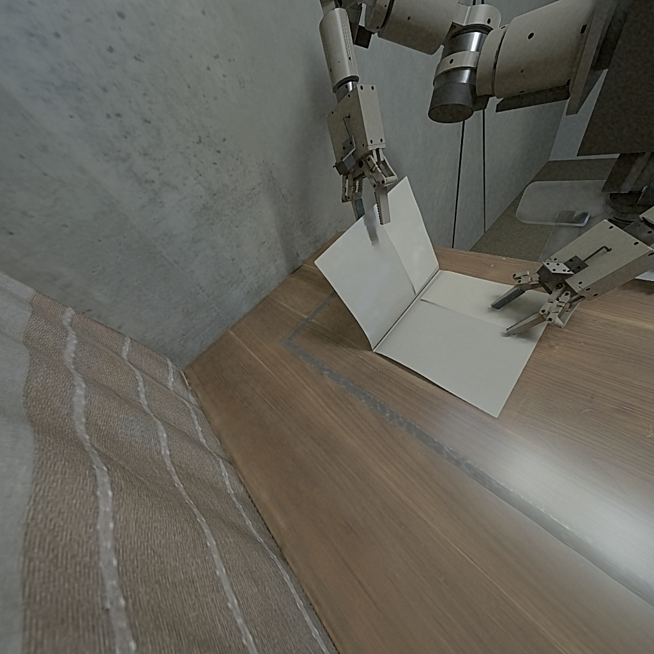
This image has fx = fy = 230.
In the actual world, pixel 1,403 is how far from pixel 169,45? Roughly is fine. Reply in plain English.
About 66 centimetres.

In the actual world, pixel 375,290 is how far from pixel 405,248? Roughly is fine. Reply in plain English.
About 13 centimetres.

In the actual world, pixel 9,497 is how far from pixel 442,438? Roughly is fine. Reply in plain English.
About 47 centimetres.

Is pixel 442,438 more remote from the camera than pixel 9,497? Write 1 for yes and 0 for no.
1

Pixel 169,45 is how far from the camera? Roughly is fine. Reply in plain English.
About 45 centimetres.

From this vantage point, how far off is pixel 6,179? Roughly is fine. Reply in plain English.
Around 39 centimetres.

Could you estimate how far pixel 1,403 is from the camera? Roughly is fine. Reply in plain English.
23 centimetres or so.

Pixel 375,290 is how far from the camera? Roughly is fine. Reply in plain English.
Roughly 47 centimetres from the viewpoint.

